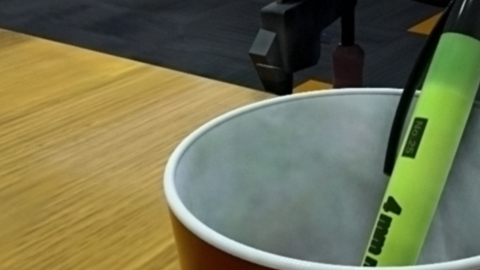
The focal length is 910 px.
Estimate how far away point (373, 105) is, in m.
0.243
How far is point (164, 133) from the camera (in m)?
0.451
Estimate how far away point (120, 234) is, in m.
0.356
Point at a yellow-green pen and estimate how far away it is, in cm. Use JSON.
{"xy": [453, 66], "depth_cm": 22.5}
